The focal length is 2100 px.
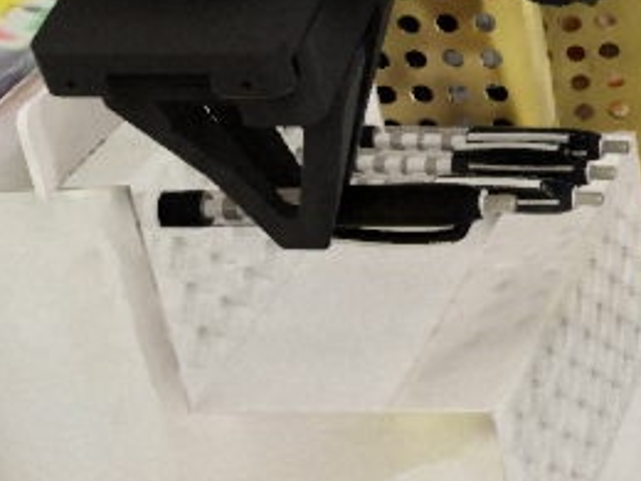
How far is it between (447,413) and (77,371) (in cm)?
11.2

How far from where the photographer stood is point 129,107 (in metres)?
0.54

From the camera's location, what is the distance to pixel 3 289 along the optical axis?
61.2 centimetres

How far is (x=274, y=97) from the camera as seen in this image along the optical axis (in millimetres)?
499

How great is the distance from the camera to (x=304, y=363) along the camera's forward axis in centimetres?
62.3

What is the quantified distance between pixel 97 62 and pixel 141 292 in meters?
0.11

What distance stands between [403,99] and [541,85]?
0.203 ft

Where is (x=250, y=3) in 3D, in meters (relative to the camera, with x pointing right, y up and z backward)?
(-0.017, 0.056, -0.498)

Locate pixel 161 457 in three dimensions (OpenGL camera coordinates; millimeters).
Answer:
(-46, -64, -622)

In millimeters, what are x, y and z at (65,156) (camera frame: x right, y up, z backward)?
(-71, 23, -596)

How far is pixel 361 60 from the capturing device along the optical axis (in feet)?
1.73

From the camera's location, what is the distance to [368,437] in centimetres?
59.2

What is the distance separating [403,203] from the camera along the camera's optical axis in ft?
1.86

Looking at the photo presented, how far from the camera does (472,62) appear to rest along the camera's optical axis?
813mm

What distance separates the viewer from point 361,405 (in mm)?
594

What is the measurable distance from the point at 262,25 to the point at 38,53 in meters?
0.06
